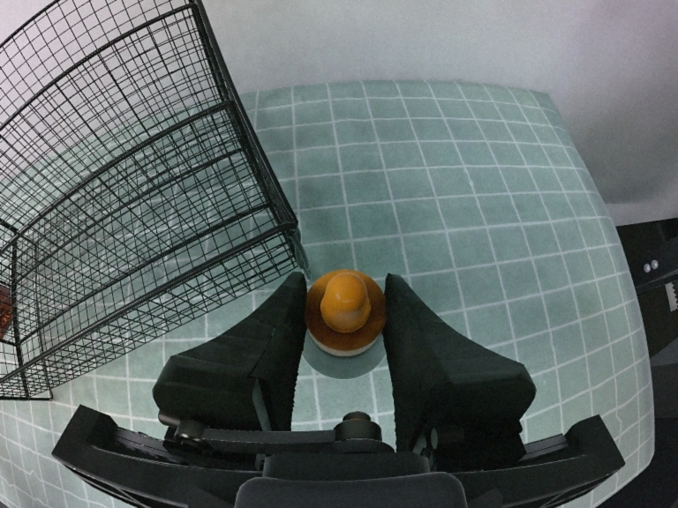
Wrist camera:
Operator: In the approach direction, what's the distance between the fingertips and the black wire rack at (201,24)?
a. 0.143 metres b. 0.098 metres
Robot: b
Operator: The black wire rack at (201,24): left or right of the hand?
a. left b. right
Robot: a
